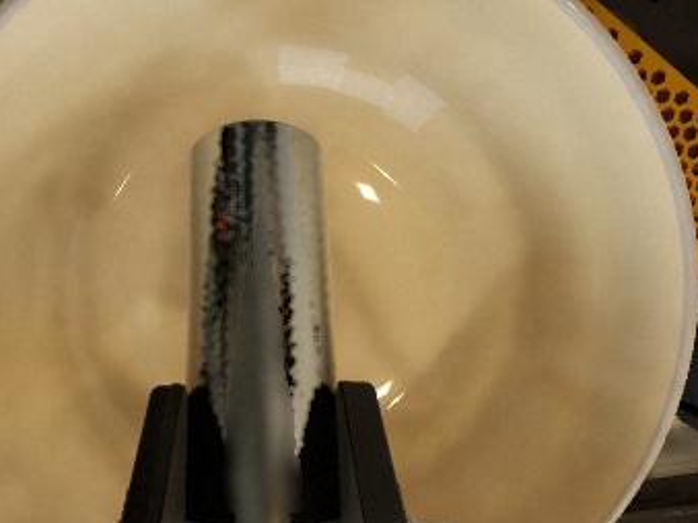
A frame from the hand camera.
Of the two, pixel (64, 373) and pixel (56, 68), which one is farther back?
I'd go with pixel (64, 373).

What's the z-distance of the silver cylinder at (264, 371) from the camera?
The silver cylinder at (264, 371) sits about 3.2 inches away.

Please estimate how far the silver cylinder at (264, 371) lies from pixel (64, 373).
It comes to 4.0 inches.

Give me the range from the camera to pixel (684, 297).
The depth is 4.6 inches.

What distance separates pixel (241, 431) from the camera?
Roughly 3.1 inches.

